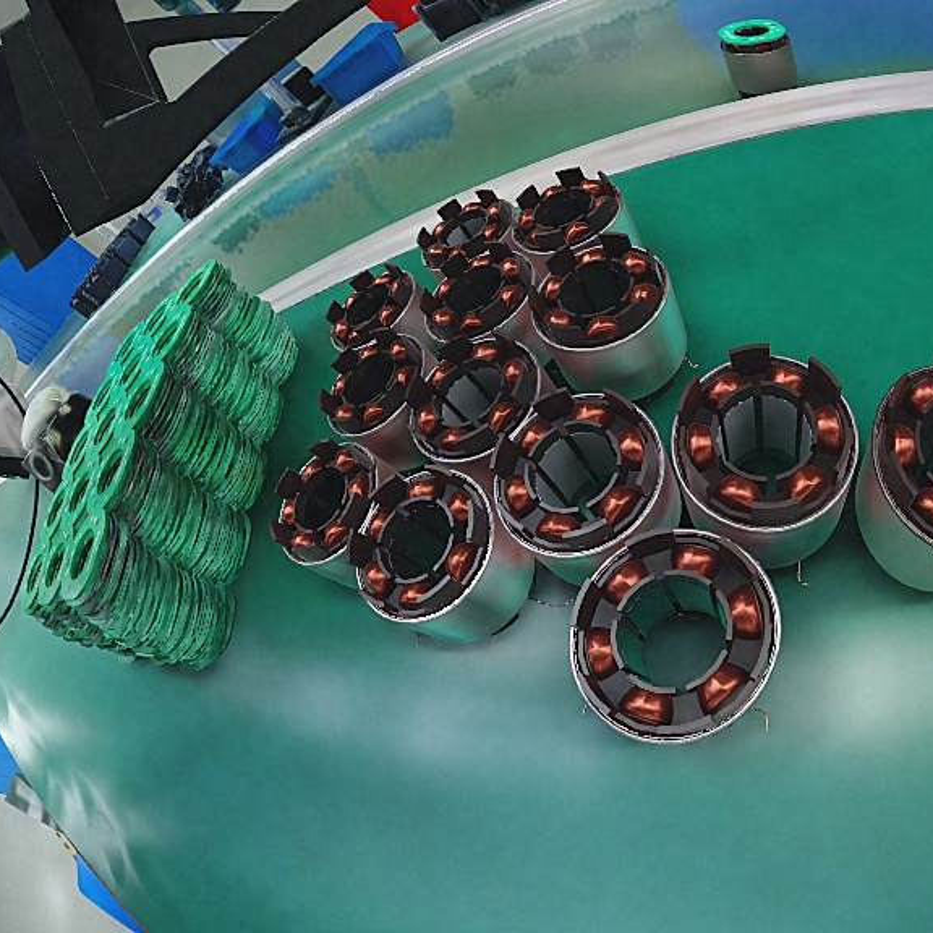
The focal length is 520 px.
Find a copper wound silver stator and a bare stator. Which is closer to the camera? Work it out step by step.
Copper wound silver stator: at (909, 514), depth ≈ 6.8 cm
Bare stator: at (532, 506), depth ≈ 12.6 cm
Depths: 6.8 < 12.6
Closer: copper wound silver stator
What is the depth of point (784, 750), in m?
0.088
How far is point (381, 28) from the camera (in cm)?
53.9
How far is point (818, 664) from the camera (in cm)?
9.2
